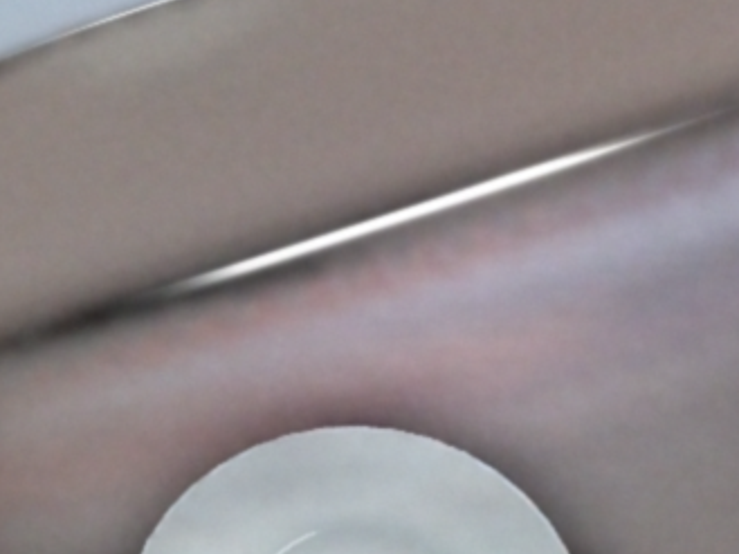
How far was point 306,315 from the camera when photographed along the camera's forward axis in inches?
5.41

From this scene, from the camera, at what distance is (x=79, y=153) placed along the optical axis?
0.311 ft

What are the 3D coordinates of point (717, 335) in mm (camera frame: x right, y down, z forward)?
(69, 13, 136)

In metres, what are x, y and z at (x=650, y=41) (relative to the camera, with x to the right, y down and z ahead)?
(0.049, -0.040, 0.117)

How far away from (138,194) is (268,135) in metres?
0.023

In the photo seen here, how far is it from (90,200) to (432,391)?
6.8 cm

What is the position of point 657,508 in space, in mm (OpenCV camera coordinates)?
(53, 44, 128)

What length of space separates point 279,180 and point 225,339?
0.034m

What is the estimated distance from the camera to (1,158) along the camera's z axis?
0.089 metres

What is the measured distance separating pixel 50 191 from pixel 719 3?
113 mm

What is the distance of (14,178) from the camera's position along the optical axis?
0.310 ft

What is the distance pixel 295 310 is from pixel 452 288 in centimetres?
3.0

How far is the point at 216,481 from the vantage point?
0.356 ft

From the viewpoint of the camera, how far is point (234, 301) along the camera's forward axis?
137mm

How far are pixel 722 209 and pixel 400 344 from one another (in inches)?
2.85

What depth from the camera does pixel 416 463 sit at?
113 mm

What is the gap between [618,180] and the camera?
0.143m

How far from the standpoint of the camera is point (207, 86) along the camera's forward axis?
3.58 inches
